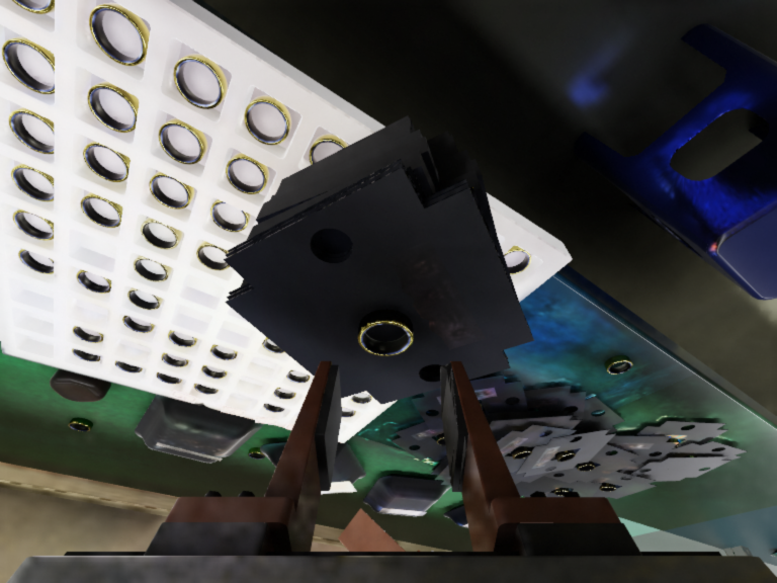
wrist-cam fingertip alignment to the surface at 586,403: 8.7 inches right and 7.5 inches down.
the surface at 58,74 lateral side vs the fingertips: Left.
planar gripper move to the surface at 176,167: 4.7 inches left and 2.9 inches up.
the surface at 586,403 ahead of fingertips along the gripper's axis: 8.0 inches.
Cam-frame gripper up/down to face the surface at 58,74: Up.
TCP approach distance the surface at 58,74: 3.3 inches.
forward end effector travel left to the surface at 176,167: 3.9 inches.
